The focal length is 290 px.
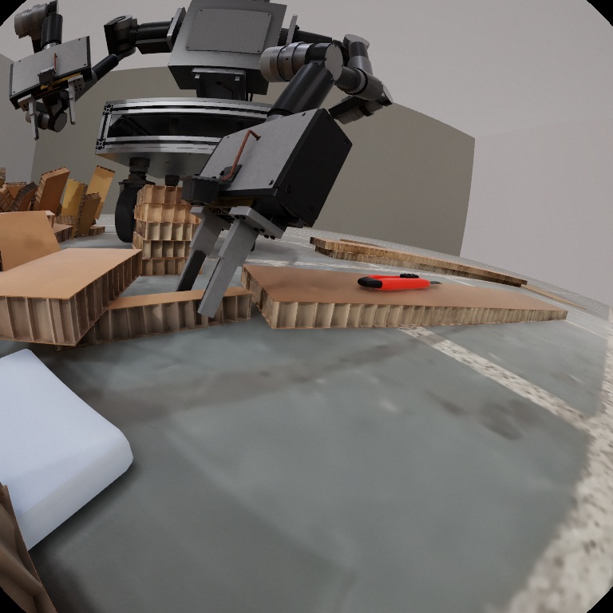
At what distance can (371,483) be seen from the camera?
0.101 m

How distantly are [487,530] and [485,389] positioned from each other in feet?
0.446

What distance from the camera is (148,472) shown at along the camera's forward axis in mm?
86

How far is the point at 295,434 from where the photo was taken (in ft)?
0.415

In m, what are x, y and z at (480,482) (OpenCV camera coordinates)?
(0.081, 0.082, 0.098)

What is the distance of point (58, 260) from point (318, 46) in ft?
1.095

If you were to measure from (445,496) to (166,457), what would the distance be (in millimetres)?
118

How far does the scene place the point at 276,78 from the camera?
0.271 metres

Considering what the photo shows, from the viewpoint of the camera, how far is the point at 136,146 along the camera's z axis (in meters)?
0.502

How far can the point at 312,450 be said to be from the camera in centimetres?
11.7

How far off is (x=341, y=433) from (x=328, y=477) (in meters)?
0.031

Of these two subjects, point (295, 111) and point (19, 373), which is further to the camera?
point (295, 111)

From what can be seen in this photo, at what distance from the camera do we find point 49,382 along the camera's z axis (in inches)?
3.63

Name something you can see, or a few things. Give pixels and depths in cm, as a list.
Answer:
- long brown honeycomb cardboard strip [275, 298]: 25.1 cm
- brown cardboard block [37, 297]: 9.9 cm

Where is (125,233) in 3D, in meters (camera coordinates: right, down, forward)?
(-0.443, -0.179, 0.589)

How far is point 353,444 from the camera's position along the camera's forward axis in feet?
0.406

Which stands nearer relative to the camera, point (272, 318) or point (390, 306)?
point (272, 318)

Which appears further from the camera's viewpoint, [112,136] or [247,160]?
[112,136]
